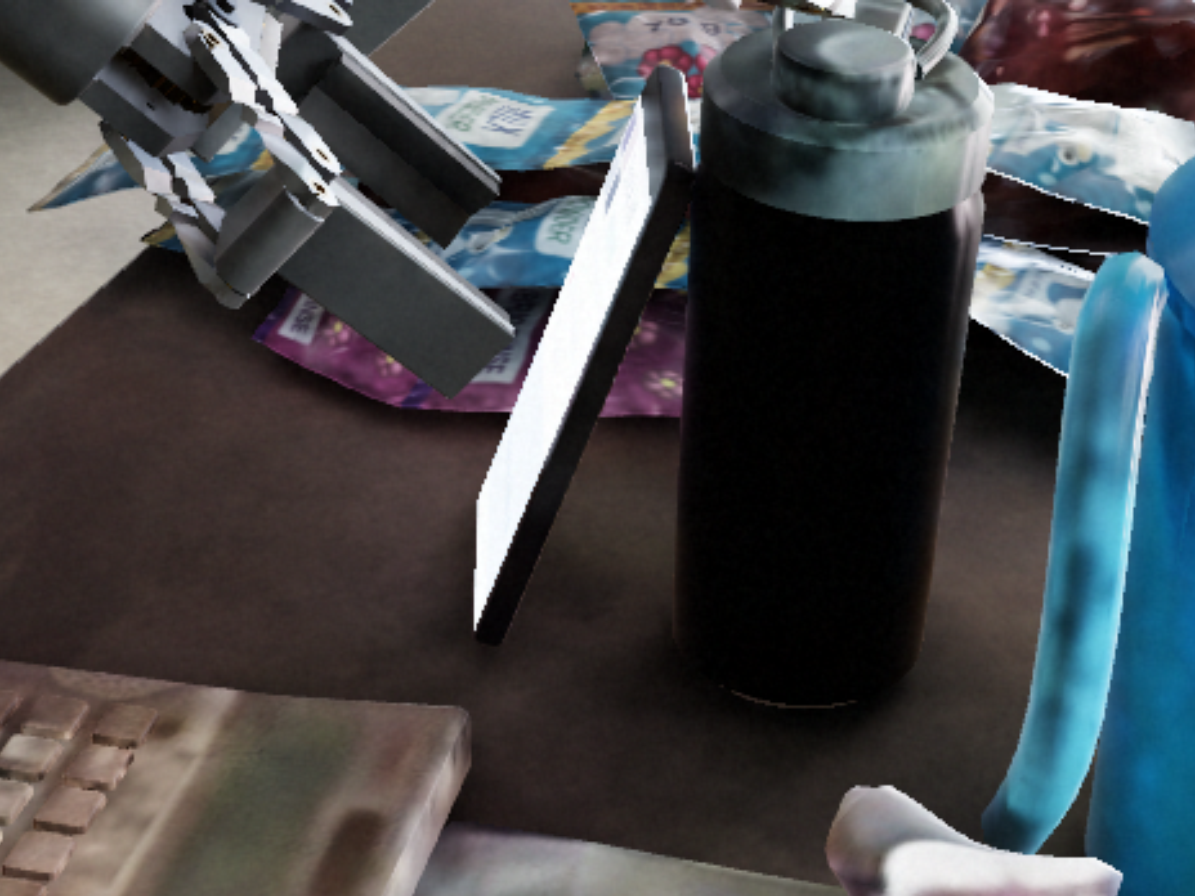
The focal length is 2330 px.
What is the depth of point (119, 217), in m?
2.352
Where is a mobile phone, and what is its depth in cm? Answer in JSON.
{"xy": [580, 338], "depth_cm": 61.5}
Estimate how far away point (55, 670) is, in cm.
60.8
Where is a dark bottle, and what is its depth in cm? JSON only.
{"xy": [828, 431], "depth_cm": 58.4}
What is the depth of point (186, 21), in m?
0.525
